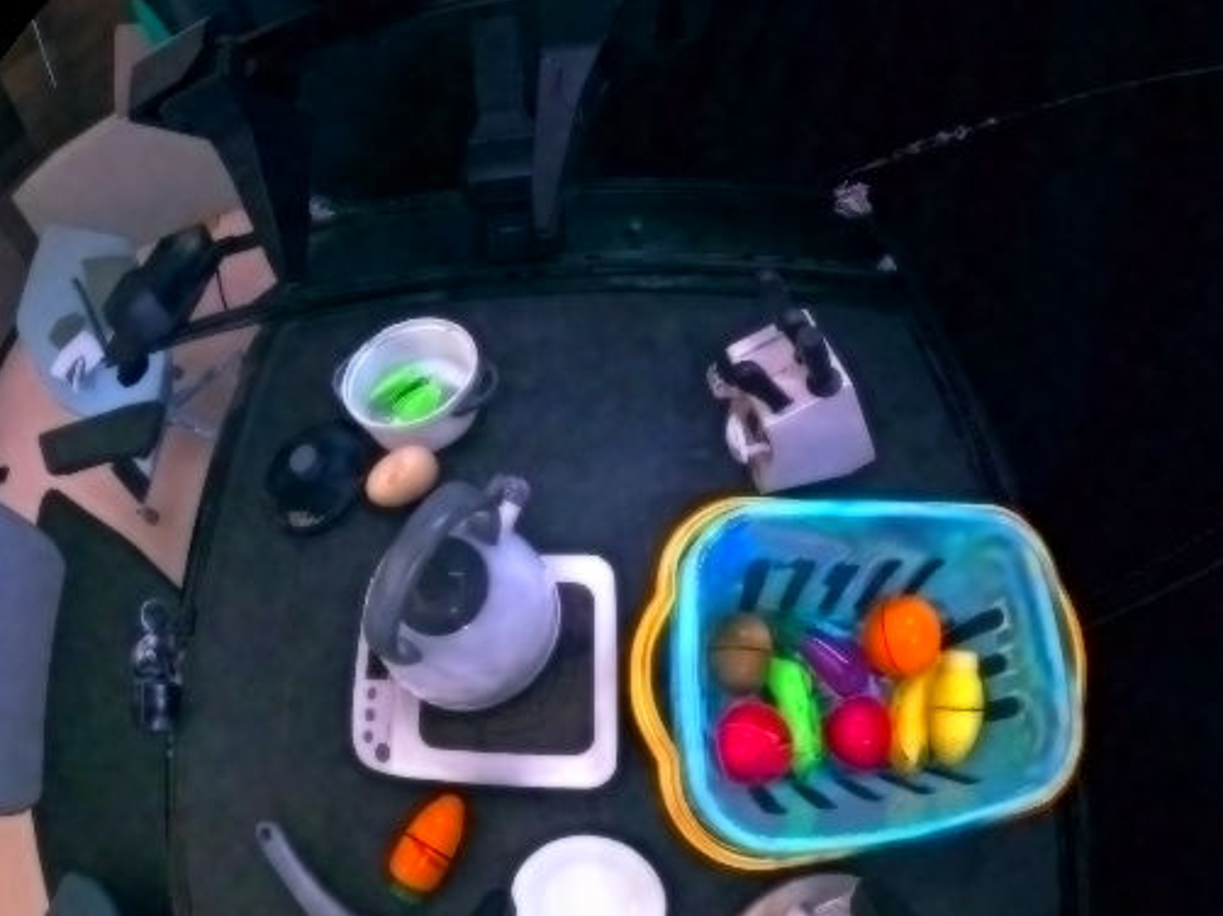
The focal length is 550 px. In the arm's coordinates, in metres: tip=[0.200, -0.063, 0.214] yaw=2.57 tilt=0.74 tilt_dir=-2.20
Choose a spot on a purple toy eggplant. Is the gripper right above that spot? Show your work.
Purple toy eggplant: at (812, 644)
Going straight down, the gripper lands at: (636, 807)
Error right in the picture ≈ 0.120 m
Error up in the picture ≈ 0.108 m
Picture right, in the arm's axes = (cos(yaw), sin(yaw)) = (cos(2.57), sin(2.57)) = (-0.841, 0.541)
Picture up, in the arm's axes = (-sin(yaw), cos(yaw)) = (-0.541, -0.841)
Move = error right * picture right + error up * picture up = 0.120 * (-0.841, 0.541) + 0.108 * (-0.541, -0.841) = (-0.159, -0.026) m
Target = tip + move = (0.200, -0.063) + (-0.159, -0.026) = (0.041, -0.089) m
Length of the move = sqrt((-0.159)^2 + (-0.026)^2) = 0.161 m
Lined up (within 0.02 m)? 0.161 >= 0.02, so no
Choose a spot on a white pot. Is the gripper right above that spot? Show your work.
White pot: at (456, 400)
Going straight down, the gripper lands at: (636, 807)
Error right in the picture ≈ -0.141 m
Error up in the picture ≈ 0.284 m
Picture right, in the arm's axes = (cos(yaw), sin(yaw)) = (cos(2.57), sin(2.57)) = (-0.841, 0.541)
Picture up, in the arm's axes = (-sin(yaw), cos(yaw)) = (-0.541, -0.841)
Move = error right * picture right + error up * picture up = -0.141 * (-0.841, 0.541) + 0.284 * (-0.541, -0.841) = (-0.035, -0.315) m
Target = tip + move = (0.200, -0.063) + (-0.035, -0.315) = (0.165, -0.378) m
Length of the move = sqrt((-0.035)^2 + (-0.315)^2) = 0.317 m
Lined up (within 0.02 m)? 0.317 >= 0.02, so no
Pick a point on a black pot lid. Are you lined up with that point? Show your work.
Black pot lid: at (293, 500)
Going straight down, the gripper lands at: (636, 807)
Error right in the picture ≈ -0.290 m
Error up in the picture ≈ 0.216 m
Picture right, in the arm's axes = (cos(yaw), sin(yaw)) = (cos(2.57), sin(2.57)) = (-0.841, 0.541)
Picture up, in the arm's axes = (-sin(yaw), cos(yaw)) = (-0.541, -0.841)
Move = error right * picture right + error up * picture up = -0.290 * (-0.841, 0.541) + 0.216 * (-0.541, -0.841) = (0.127, -0.339) m
Target = tip + move = (0.200, -0.063) + (0.127, -0.339) = (0.327, -0.402) m
Length of the move = sqrt(0.127^2 + (-0.339)^2) = 0.362 m
Lined up (within 0.02 m)? 0.362 >= 0.02, so no
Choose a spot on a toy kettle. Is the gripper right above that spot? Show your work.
Toy kettle: at (505, 654)
Going straight down, the gripper lands at: (636, 807)
Error right in the picture ≈ -0.076 m
Error up in the picture ≈ 0.089 m
Picture right, in the arm's axes = (cos(yaw), sin(yaw)) = (cos(2.57), sin(2.57)) = (-0.841, 0.541)
Picture up, in the arm's axes = (-sin(yaw), cos(yaw)) = (-0.541, -0.841)
Move = error right * picture right + error up * picture up = -0.076 * (-0.841, 0.541) + 0.089 * (-0.541, -0.841) = (0.016, -0.116) m
Target = tip + move = (0.200, -0.063) + (0.016, -0.116) = (0.216, -0.179) m
Length of the move = sqrt(0.016^2 + (-0.116)^2) = 0.117 m
Lined up (within 0.02 m)? 0.117 >= 0.02, so no
